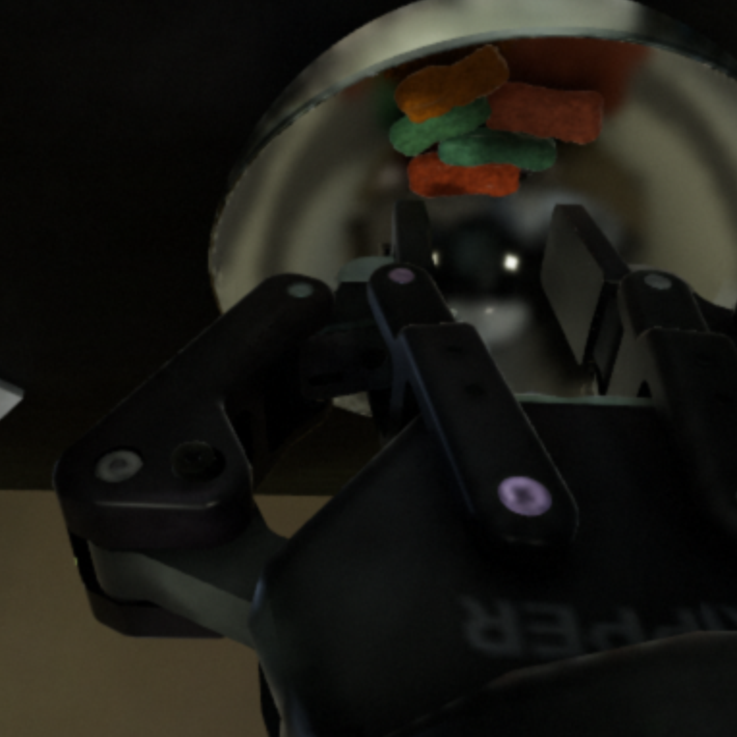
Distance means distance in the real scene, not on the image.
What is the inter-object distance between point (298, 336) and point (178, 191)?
112mm

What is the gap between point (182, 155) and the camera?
7.48 inches

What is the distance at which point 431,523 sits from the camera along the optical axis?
8.2 cm

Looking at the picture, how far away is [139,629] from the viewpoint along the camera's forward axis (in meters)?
0.093

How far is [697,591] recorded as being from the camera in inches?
3.00

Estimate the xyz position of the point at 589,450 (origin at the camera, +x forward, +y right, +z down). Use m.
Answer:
(0.093, 0.029, 0.010)

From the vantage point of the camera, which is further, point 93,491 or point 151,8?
point 151,8

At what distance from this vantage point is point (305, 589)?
0.241 feet

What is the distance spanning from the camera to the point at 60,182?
7.80 inches

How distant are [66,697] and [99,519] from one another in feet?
1.055

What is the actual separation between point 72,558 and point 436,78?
0.335m

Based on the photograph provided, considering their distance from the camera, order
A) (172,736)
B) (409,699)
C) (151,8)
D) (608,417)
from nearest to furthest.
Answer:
(409,699) < (608,417) < (151,8) < (172,736)

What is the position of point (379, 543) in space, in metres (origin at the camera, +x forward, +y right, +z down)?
(0.079, 0.001, 0.019)

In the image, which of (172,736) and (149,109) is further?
(172,736)

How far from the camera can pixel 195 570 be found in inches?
3.23

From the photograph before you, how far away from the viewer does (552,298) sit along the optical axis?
0.540 feet

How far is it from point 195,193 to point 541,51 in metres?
0.107
